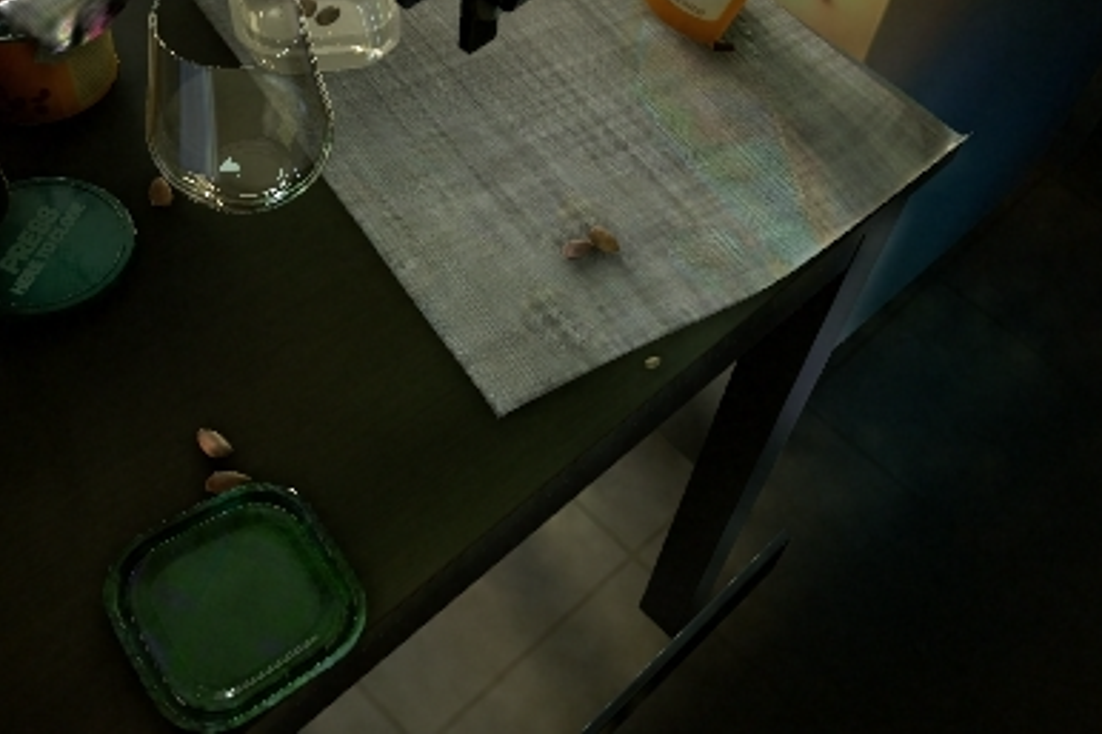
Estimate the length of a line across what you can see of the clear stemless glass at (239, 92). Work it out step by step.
True size: about 8.0 cm
Endpoints: (148, 92), (324, 92)
Apparent size = 324 - 148 = 176 px
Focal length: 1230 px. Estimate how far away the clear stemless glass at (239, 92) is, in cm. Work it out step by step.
Depth = focal length * true size / apparent size = 1230 * 8.0 / 176 = 55.9 cm
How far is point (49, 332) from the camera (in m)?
0.580
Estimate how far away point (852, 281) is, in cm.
84.9
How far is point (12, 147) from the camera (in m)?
0.642
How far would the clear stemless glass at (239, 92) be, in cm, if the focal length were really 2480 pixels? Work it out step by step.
Depth = focal length * true size / apparent size = 2480 * 8.0 / 176 = 112.7 cm
